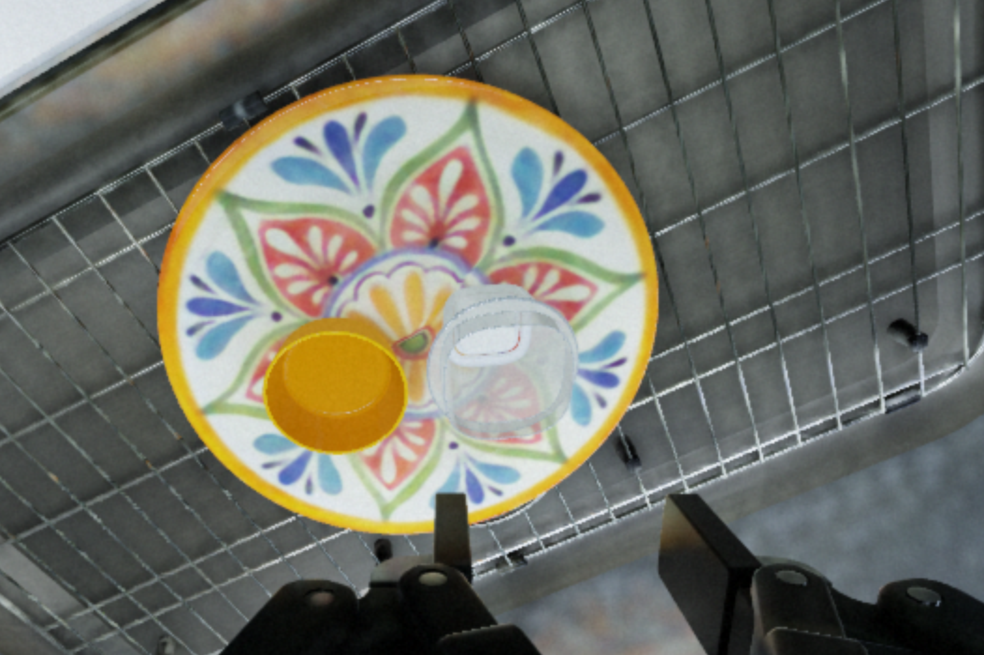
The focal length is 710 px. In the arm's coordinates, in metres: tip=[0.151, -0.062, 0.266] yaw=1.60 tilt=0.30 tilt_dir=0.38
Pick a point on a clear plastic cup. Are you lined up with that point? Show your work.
Clear plastic cup: at (483, 320)
Going straight down, the gripper lands at: (450, 226)
Error right in the image ≈ 0.008 m
Error up in the image ≈ -0.025 m
Image right, in the arm's axes = (cos(yaw), sin(yaw)) = (cos(1.60), sin(1.60)) = (-0.029, 1.000)
Image up, in the arm's axes = (-sin(yaw), cos(yaw)) = (-1.000, -0.029)
Move = error right * image right + error up * image up = 0.008 * (-0.029, 1.000) + (-0.025) * (-1.000, -0.029) = (0.025, 0.009) m
Goal = tip + move = (0.151, -0.062) + (0.025, 0.009) = (0.176, -0.053) m
Length of the move = sqrt(0.025^2 + 0.009^2) = 0.027 m
Lined up (within 0.02 m)? 0.027 >= 0.02, so no
